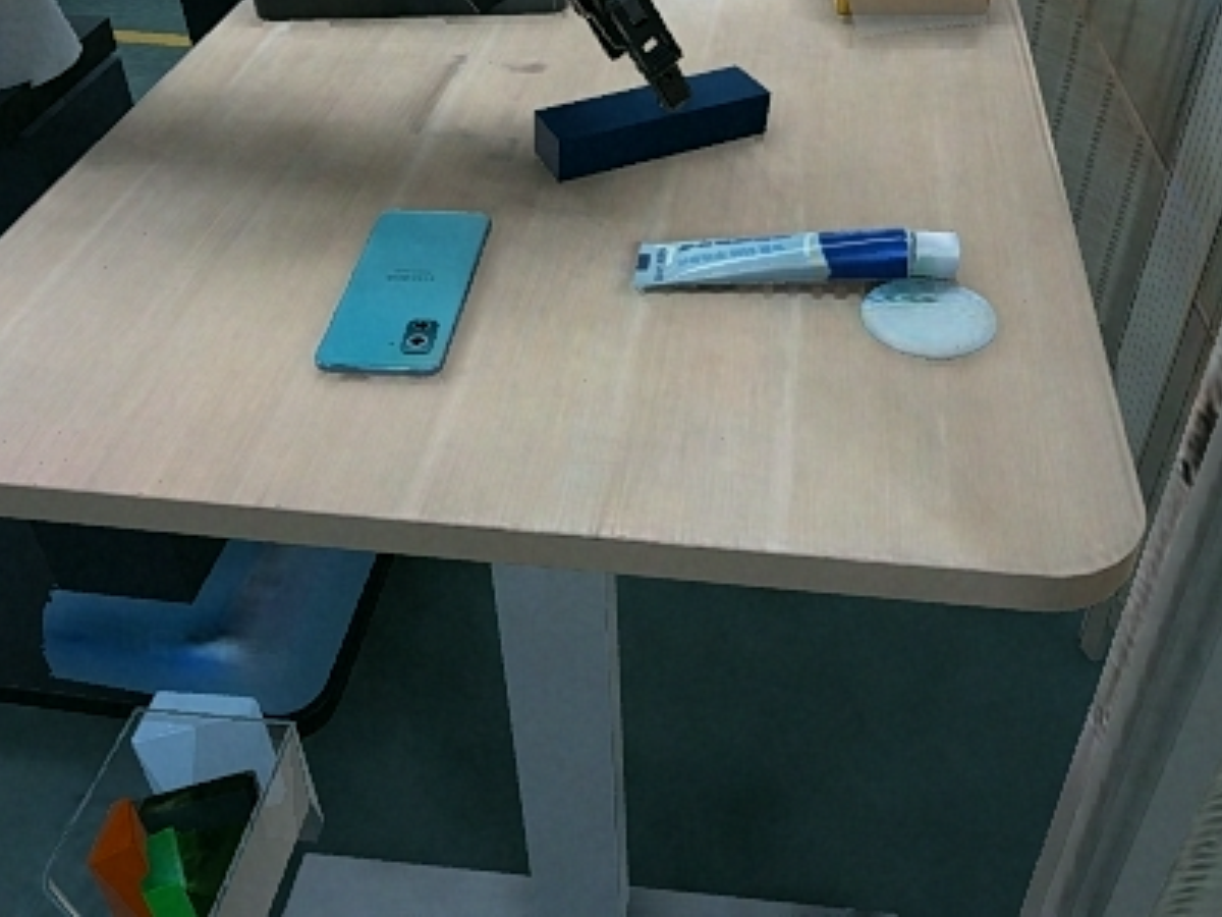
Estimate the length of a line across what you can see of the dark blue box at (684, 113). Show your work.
True size ≈ 17.1 cm
Edge pixels: (535, 149), (769, 93)
Apparent size = √((769 − 535)² + (149 − 93)²) = 241 px
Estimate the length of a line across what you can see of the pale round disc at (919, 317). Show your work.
True size ≈ 7.7 cm
Edge pixels: (861, 317), (995, 317)
Apparent size = 995 − 861 = 134 px
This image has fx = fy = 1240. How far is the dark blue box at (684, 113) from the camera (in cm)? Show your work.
Distance = focal length × true size / apparent size = 1240 × 17.1 / 241 = 88.0 cm
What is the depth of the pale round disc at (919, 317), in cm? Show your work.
Distance = focal length × true size / apparent size = 1240 × 7.7 / 134 = 71.3 cm
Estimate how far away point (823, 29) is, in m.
1.055
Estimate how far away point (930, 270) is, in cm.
73.8
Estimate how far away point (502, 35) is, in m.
1.051
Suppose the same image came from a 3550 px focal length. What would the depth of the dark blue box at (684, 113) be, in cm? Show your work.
Distance = focal length × true size / apparent size = 3550 × 17.1 / 241 = 251.9 cm
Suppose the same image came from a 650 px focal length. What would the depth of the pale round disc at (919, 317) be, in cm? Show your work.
Distance = focal length × true size / apparent size = 650 × 7.7 / 134 = 37.4 cm
